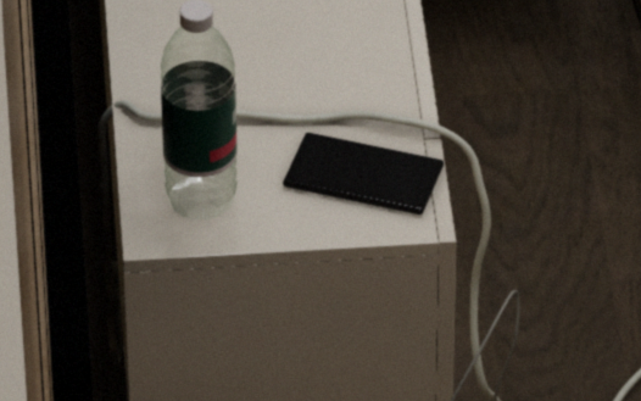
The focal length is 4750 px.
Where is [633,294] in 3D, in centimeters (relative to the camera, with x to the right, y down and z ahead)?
(32.9, 9.9, 499.4)

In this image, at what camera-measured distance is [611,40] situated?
5.291m

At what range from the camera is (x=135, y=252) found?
441.8cm

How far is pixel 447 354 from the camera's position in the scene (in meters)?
4.528

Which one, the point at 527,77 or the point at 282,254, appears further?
the point at 527,77

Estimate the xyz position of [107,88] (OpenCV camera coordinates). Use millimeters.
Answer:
(-225, -118, 5018)

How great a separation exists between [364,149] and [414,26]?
194 millimetres

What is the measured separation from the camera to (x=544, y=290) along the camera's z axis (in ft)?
16.400

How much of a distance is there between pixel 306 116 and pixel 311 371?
0.244 meters

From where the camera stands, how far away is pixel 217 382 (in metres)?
4.528

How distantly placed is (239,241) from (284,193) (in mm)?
79

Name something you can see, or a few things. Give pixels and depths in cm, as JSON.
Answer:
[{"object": "clear water bottle", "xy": [208, 100], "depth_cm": 434.1}, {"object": "black smartphone", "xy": [335, 162], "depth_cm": 449.6}]

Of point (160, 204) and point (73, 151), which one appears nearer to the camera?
point (73, 151)

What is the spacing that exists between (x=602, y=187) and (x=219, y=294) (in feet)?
2.569

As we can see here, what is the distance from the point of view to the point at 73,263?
4.094 meters

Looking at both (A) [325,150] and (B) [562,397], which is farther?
(B) [562,397]

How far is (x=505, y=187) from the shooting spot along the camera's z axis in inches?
201.43

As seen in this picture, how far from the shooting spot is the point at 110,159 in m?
4.956
